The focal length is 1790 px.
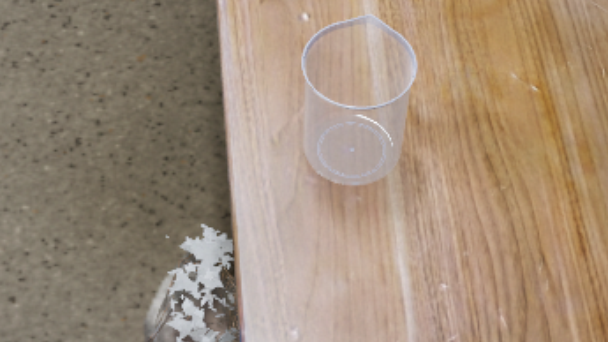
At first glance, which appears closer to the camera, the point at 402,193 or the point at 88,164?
the point at 402,193

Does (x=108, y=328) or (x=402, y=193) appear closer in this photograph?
(x=402, y=193)

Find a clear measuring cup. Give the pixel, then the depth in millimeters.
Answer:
[360,60], 1231 millimeters

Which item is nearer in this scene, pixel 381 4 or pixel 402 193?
pixel 402 193

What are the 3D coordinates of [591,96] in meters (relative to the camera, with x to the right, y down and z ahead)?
(0.207, -0.054, 1.292)

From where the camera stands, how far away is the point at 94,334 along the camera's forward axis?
7.129ft

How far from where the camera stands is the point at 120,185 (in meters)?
2.305

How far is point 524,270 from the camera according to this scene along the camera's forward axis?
47.30 inches

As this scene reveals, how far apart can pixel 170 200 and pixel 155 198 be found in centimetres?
1.8

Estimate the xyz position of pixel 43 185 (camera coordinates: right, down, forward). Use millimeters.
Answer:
(-336, 19, 2301)

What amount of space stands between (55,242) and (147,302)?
0.484 ft

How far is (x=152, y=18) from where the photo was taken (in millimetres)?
2476

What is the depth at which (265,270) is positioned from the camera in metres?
1.195

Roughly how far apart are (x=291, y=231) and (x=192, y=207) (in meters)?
1.083

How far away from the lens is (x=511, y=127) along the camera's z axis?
127.3 centimetres

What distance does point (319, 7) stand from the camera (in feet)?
4.380

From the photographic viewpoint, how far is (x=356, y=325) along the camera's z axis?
117.2cm
